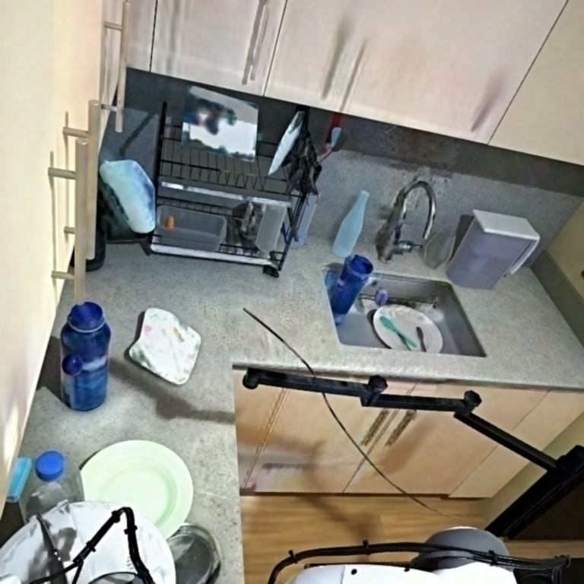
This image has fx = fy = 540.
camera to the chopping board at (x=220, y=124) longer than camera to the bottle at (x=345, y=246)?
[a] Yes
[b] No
b
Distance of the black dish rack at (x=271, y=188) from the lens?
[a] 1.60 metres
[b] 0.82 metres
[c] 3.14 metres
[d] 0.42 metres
a
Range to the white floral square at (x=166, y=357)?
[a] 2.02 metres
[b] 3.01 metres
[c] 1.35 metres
c
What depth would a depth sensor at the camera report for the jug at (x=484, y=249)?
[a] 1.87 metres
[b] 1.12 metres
a
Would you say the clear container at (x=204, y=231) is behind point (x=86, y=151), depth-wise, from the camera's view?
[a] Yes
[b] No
a
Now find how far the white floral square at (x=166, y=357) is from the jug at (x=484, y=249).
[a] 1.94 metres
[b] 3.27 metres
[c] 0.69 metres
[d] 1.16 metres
d
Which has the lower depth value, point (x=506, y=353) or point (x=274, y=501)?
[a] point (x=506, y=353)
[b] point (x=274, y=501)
a
